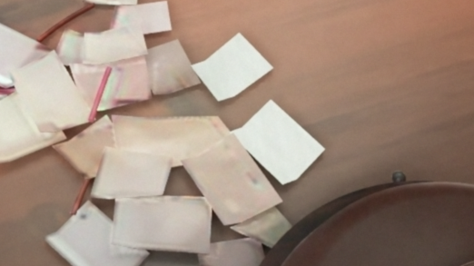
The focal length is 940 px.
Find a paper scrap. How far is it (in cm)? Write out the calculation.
Pixel: (117, 165)
Endpoints: (97, 171), (166, 182)
Size in the image = sqrt((166 - 97)^2 + (182 - 171)^2) = 70 px
Real size ≈ 2.5 cm
Depth = focal length * real size / size in the image = 940 * 2.5 / 70 = 33.6 cm
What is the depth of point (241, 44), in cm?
36.9
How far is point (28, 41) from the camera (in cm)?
36.8
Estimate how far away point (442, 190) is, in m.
0.300
